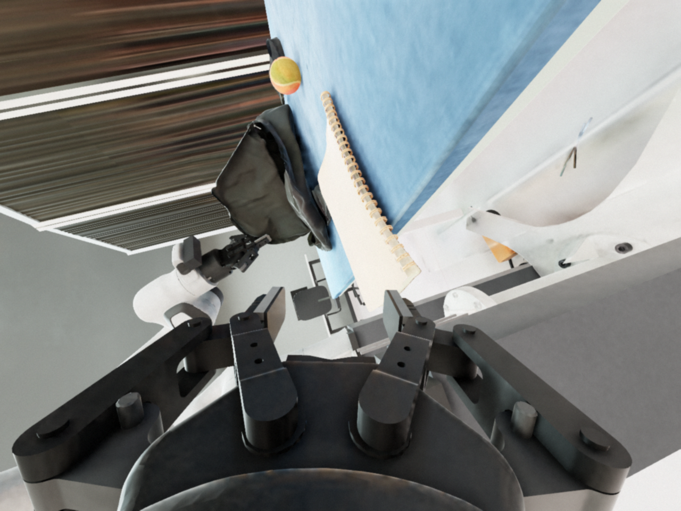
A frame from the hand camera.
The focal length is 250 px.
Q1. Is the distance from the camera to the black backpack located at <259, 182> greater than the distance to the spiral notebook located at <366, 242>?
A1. yes

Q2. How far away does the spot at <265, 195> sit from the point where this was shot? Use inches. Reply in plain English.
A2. Looks like 22.0 inches.

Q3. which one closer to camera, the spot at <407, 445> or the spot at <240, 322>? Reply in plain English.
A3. The spot at <407, 445> is closer.

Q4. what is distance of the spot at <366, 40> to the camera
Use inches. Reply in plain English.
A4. Somewhere near 6.1 inches.

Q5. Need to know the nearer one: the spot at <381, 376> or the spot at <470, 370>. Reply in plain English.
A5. The spot at <381, 376> is the nearer one.

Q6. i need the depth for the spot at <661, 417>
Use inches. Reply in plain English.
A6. I'd say 8.9 inches.

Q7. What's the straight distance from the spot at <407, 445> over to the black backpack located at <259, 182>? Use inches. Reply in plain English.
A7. I get 22.3 inches.

